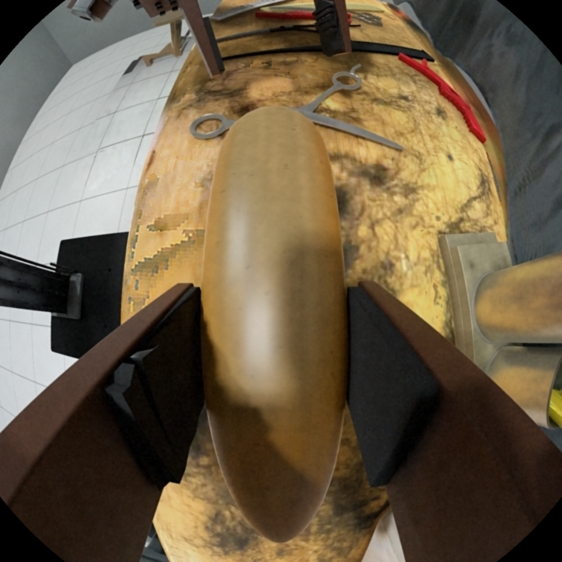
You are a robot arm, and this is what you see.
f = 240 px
Query: distance from camera to the silver thinning shears at pixel (x=309, y=107) (cm)? Roughly is fine. Answer in JSON.
Result: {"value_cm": 13}
Query: distance from camera to the black tail comb at pixel (x=357, y=45) (cm)? Roughly is fine. Answer in JSON.
Result: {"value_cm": 15}
Query: distance from camera to the large brown brush at pixel (x=256, y=274) (cm)? Roughly is fine. Answer in JSON.
Result: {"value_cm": 5}
Query: distance from camera to the red hair clip at pixel (x=466, y=111) (cm)? Roughly is fine. Answer in JSON.
Result: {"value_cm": 13}
